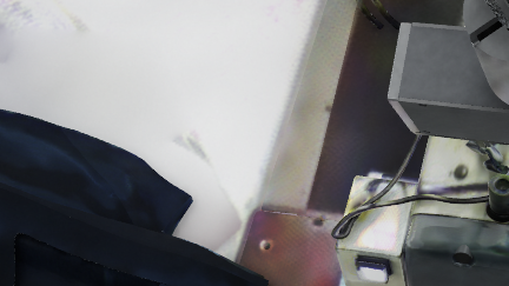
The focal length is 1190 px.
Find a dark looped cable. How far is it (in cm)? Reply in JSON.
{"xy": [355, 213], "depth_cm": 86.3}
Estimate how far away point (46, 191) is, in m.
1.22
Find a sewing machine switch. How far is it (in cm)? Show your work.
Position in the image: (375, 275)
Opposite edges: (355, 270), (387, 275)
Apparent size = √((387 − 355)² + (275 − 270)²) = 32 px
True size ≈ 2.3 cm
Depth = focal length × true size ÷ apparent size = 1190 × 2.3 ÷ 32 = 85.5 cm
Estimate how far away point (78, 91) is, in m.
1.40
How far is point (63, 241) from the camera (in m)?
1.17
